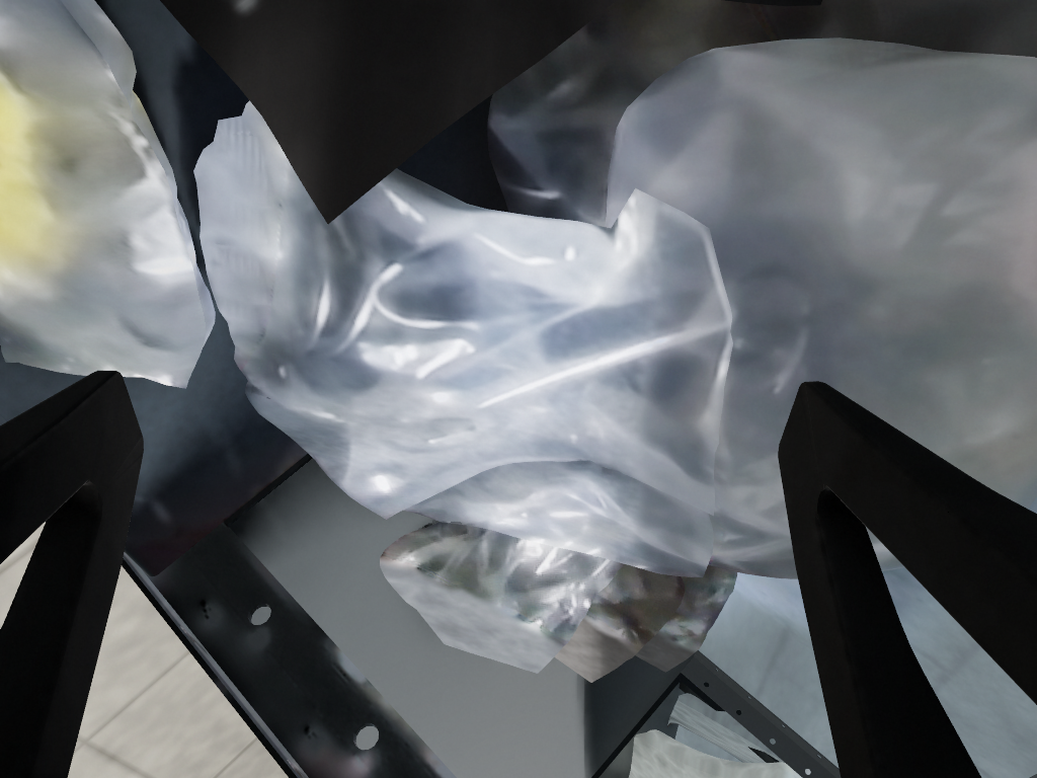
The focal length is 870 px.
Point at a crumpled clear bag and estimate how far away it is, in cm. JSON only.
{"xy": [434, 337], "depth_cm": 23.3}
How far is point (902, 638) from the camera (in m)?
0.105
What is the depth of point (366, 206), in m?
0.192
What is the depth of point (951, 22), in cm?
27.0
